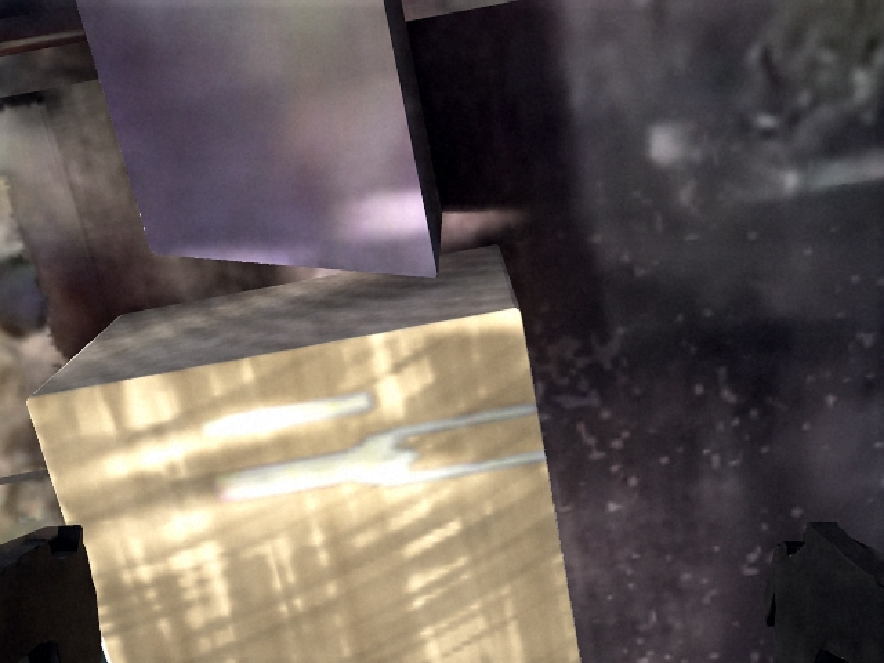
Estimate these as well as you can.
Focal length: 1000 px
* **end effector aim correction toward the spot at pixel x=239, y=15:** Left: 29 mm, up: 47 mm
* **fingertips to the spot at pixel x=199, y=489 along approach axis:** 36 mm
* **lateral move to align with the spot at pixel x=199, y=489:** Left: 34 mm
* **lateral move to align with the spot at pixel x=73, y=439:** Left: 51 mm
